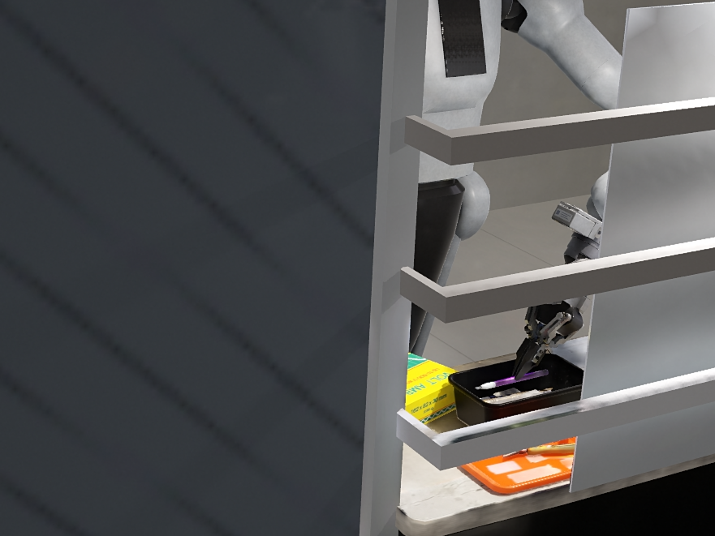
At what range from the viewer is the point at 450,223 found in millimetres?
2582

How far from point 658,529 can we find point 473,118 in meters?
0.741

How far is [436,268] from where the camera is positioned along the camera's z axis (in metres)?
2.639

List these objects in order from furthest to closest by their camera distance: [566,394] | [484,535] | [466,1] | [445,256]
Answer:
[445,256], [466,1], [566,394], [484,535]

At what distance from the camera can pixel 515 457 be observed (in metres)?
2.073

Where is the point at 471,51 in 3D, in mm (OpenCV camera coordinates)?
(181, -342, 2430)

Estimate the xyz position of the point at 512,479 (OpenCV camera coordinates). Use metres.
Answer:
(0.202, 0.277, 2.015)

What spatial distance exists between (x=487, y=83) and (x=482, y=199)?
232mm

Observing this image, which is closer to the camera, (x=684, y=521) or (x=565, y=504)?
(x=565, y=504)

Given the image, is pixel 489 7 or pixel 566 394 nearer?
pixel 566 394

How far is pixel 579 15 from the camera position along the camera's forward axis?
2544 millimetres

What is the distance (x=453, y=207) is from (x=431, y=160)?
11.5cm

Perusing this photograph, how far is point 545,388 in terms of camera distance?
2260 millimetres

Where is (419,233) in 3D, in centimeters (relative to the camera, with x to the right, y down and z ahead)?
(10.4, -5.7, 255.5)

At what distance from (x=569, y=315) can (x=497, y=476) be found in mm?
268

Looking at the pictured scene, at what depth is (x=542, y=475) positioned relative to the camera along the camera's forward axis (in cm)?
202.9

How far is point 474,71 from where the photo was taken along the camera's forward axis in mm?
2434

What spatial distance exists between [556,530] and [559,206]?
0.449 m

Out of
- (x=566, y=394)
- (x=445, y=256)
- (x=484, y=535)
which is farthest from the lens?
(x=445, y=256)

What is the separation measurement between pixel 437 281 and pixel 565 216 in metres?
0.609

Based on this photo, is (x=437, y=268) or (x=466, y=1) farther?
(x=437, y=268)

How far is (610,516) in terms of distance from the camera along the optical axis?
2.082 metres

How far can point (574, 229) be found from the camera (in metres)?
2.130
